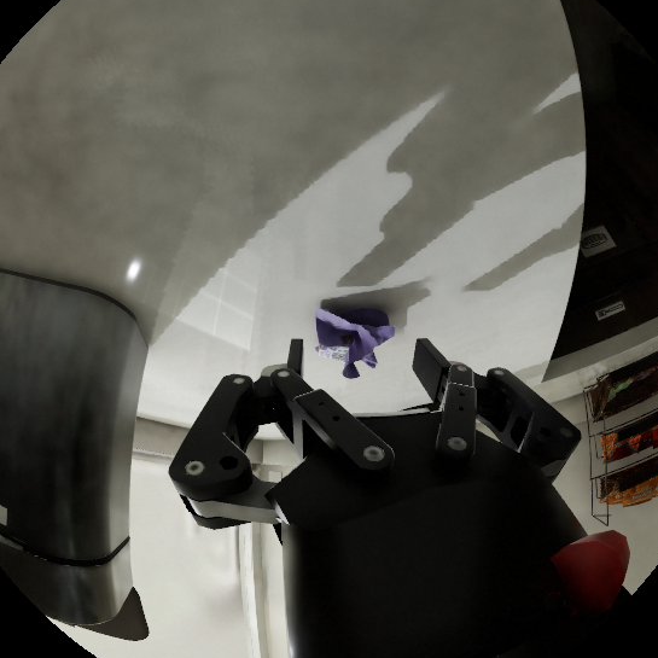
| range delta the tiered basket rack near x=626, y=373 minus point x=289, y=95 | 358 millimeters |
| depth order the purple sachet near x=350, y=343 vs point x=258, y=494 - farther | the purple sachet near x=350, y=343 |
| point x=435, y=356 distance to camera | 141 millimeters |
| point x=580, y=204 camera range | 87 millimeters |
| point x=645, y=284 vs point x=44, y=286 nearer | point x=44, y=286 |
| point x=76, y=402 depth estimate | 113 millimeters |
